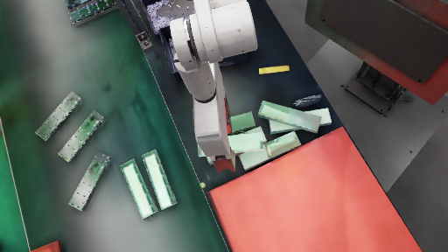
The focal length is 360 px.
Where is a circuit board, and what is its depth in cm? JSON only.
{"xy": [85, 189], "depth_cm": 98.0}
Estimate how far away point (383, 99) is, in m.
1.33
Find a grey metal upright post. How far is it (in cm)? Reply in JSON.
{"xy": [137, 26], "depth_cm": 109.3}
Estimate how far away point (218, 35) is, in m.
0.46
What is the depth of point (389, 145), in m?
1.29
